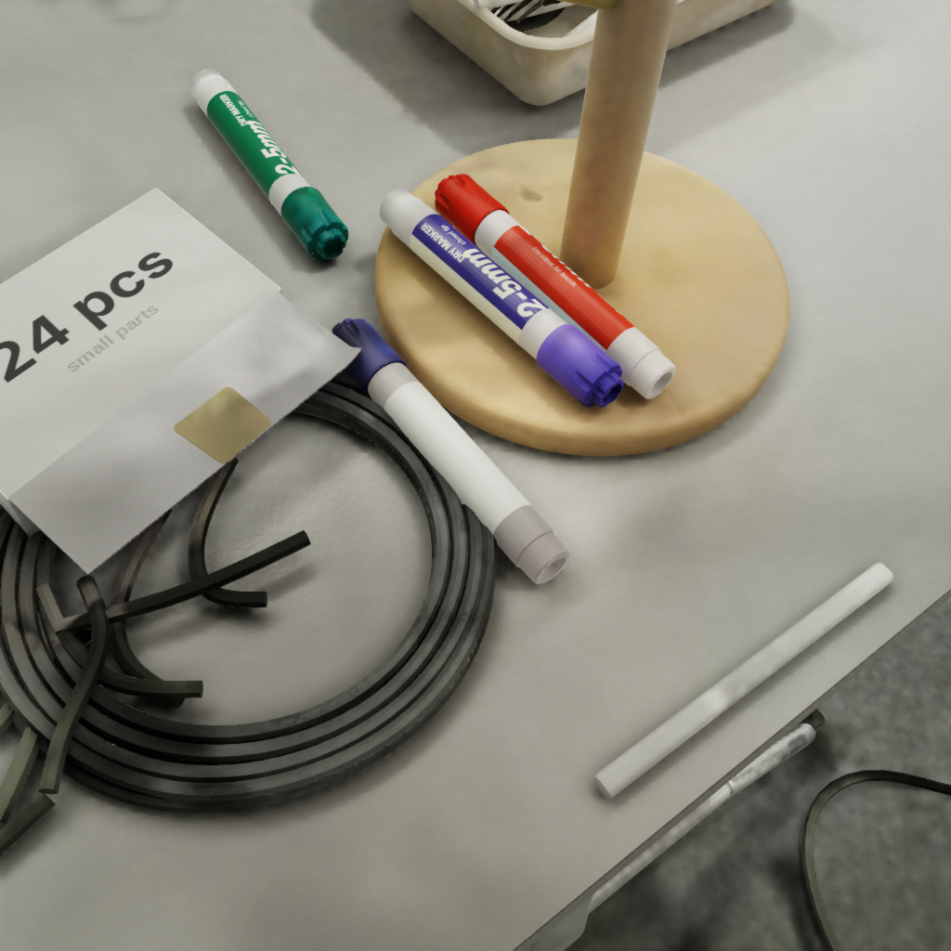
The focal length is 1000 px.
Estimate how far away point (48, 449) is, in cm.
31.0
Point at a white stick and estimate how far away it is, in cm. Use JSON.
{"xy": [644, 759], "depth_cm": 29.1}
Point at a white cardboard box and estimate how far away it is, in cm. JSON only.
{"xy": [113, 375], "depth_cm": 32.8}
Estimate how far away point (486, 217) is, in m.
0.38
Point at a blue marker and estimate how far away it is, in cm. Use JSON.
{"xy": [489, 291], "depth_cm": 36.1}
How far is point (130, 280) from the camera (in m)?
0.35
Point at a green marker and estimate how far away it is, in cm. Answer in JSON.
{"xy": [279, 187], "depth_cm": 40.6}
